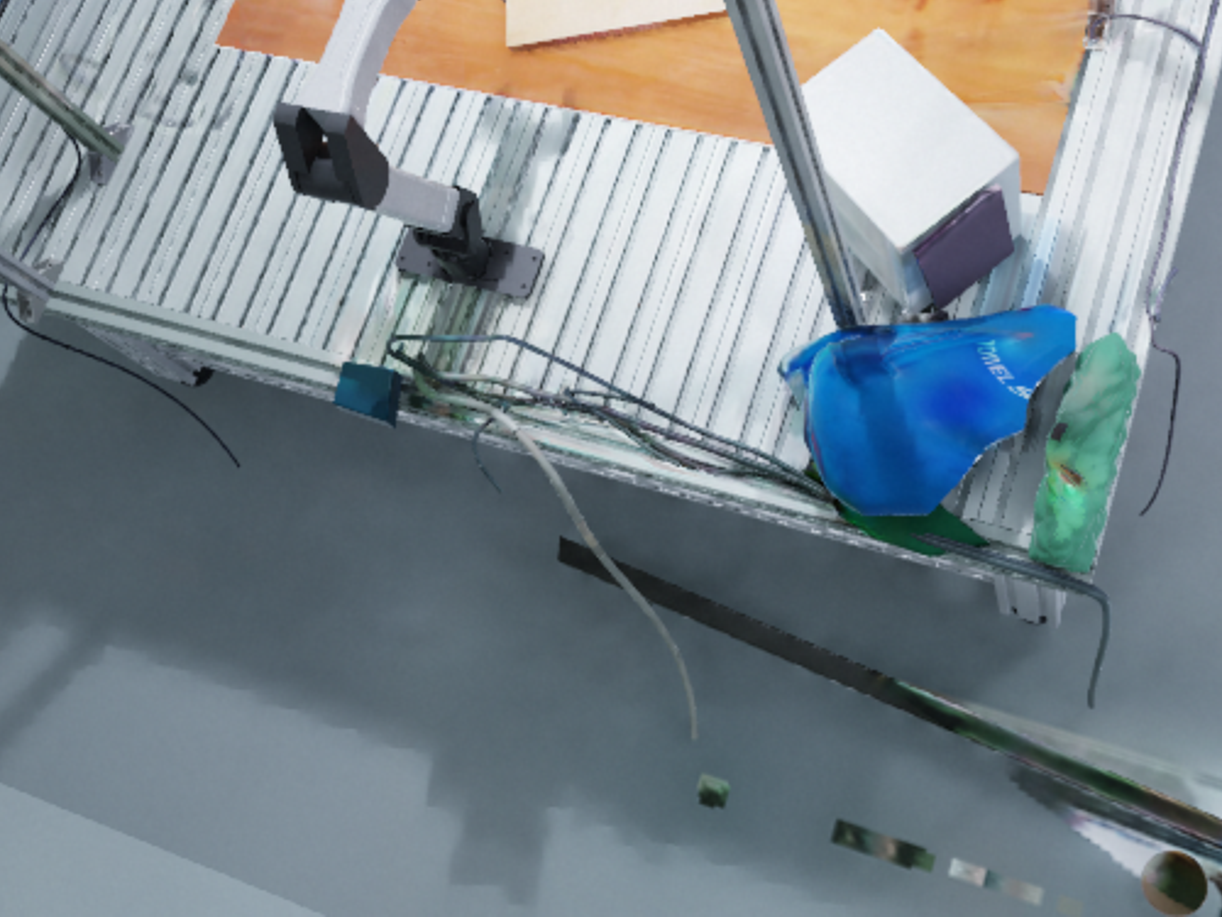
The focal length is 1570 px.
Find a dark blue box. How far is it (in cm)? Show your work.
Position in the image: (355, 392)
Opposite edges: (337, 384), (400, 400)
Apparent span = √((400 − 337)² + (400 − 384)²) = 65 px
True span ≈ 8.5 cm
Depth = focal length × true span / apparent span = 1570 × 8.5 / 65 = 205.3 cm
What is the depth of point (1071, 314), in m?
1.778
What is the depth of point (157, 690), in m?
2.787
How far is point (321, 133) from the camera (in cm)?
170.3
